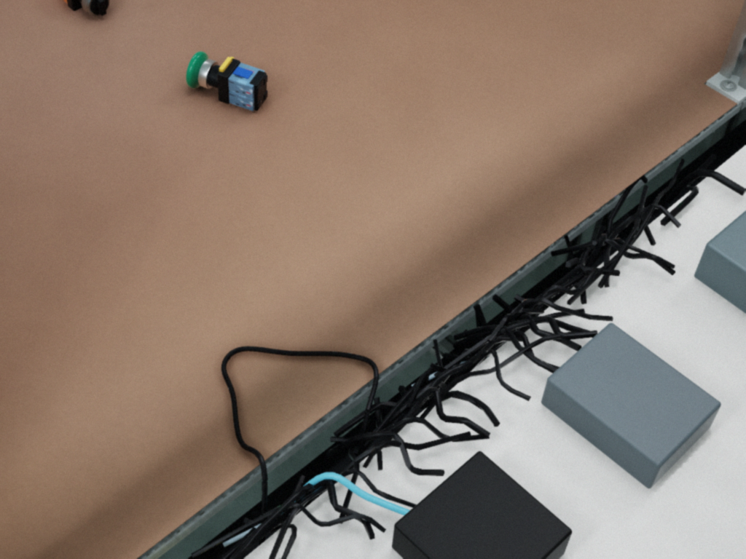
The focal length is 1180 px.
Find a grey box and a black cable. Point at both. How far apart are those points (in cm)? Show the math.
Grey box: at (660, 414), depth ≈ 99.3 cm
Black cable: at (366, 413), depth ≈ 101.0 cm
Difference across the image ≈ 24.6 cm
Depth difference = 101.0 − 99.3 = 1.7 cm
Total distance = √(difference across the image² + depth difference²) = √(24.6² + 1.7²) = 24.7 cm
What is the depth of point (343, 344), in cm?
105.9
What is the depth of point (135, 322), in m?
1.06
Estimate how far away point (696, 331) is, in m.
1.10
